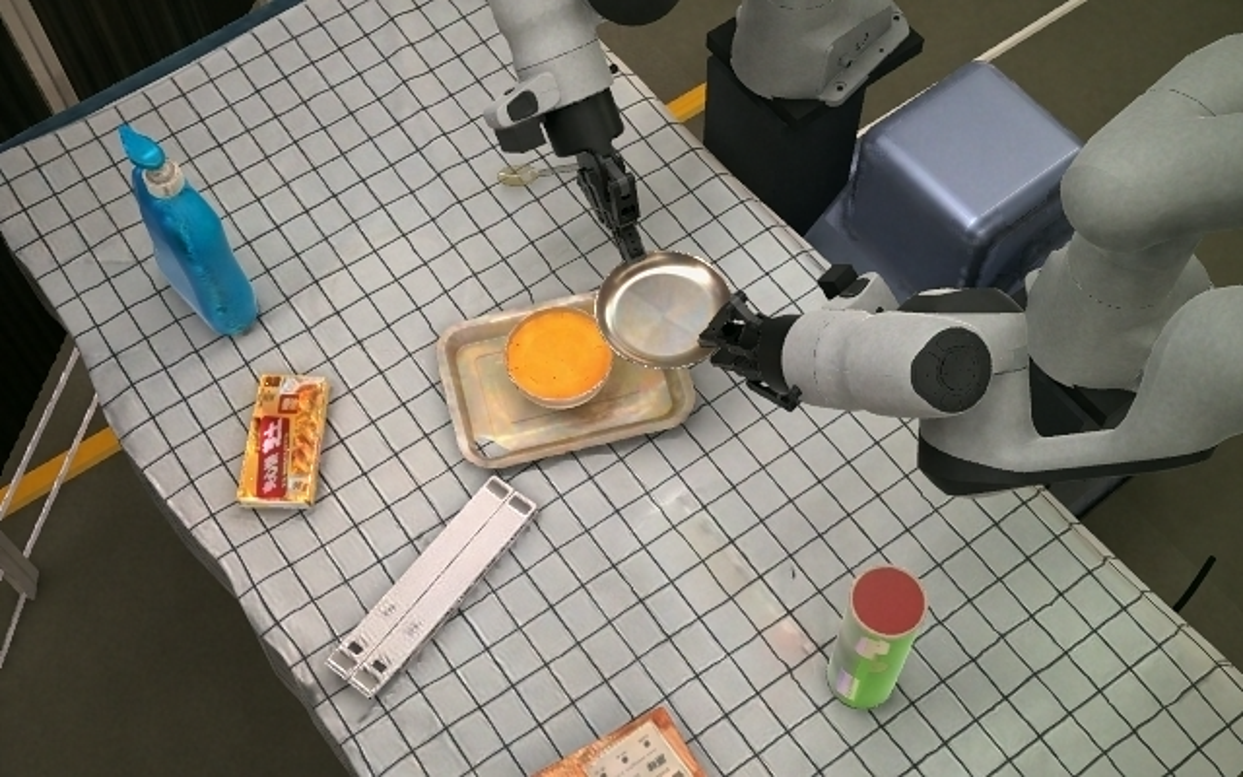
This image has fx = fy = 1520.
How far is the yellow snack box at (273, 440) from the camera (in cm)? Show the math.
Real size: about 7.7 cm
Endpoints: (248, 437), (320, 447)
Apparent size = sqrt((320 - 248)^2 + (447 - 437)^2) = 73 px
Distance from the camera = focal length * real size / apparent size = 1520 * 7.7 / 73 = 160.3 cm
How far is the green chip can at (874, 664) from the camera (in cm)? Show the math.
Real size: about 6.4 cm
Endpoints: (833, 649), (899, 674)
Apparent size = sqrt((899 - 833)^2 + (674 - 649)^2) = 71 px
Distance from the camera = focal length * real size / apparent size = 1520 * 6.4 / 71 = 137.0 cm
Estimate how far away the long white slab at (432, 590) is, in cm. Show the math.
Real size: about 25.6 cm
Endpoints: (349, 683), (520, 493)
Apparent size = sqrt((520 - 349)^2 + (683 - 493)^2) = 256 px
Distance from the camera = focal length * real size / apparent size = 1520 * 25.6 / 256 = 152.0 cm
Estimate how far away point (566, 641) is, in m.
1.508
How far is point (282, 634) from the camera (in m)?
1.516
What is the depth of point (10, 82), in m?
2.019
